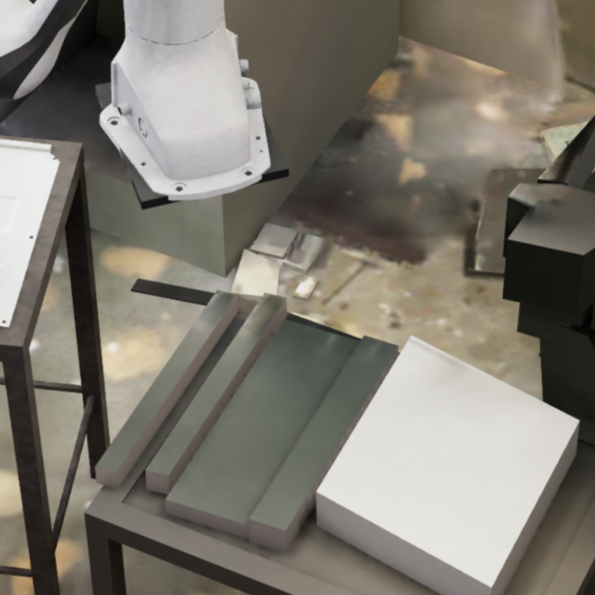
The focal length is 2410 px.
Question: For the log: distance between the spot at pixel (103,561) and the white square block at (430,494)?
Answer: Roughly 0.38 meters

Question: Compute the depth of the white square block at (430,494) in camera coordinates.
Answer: Roughly 2.56 meters

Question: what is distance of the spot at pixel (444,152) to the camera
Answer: Roughly 3.62 meters

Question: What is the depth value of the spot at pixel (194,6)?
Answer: Roughly 2.60 meters

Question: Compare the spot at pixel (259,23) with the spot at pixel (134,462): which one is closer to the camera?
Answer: The spot at pixel (134,462)

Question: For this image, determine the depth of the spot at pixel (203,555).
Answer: Roughly 2.58 meters

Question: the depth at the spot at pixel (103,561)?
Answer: Roughly 2.67 meters

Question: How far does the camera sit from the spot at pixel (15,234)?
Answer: Roughly 2.68 meters

